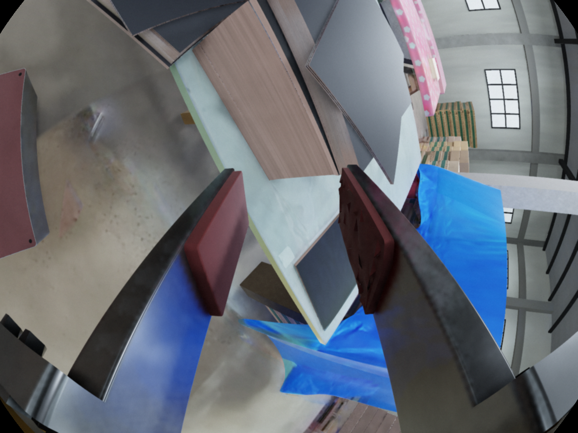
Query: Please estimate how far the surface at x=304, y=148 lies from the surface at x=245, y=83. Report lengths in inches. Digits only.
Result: 4.7
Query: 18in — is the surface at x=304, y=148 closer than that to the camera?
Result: Yes
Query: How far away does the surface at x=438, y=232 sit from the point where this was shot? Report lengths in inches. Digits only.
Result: 48.4
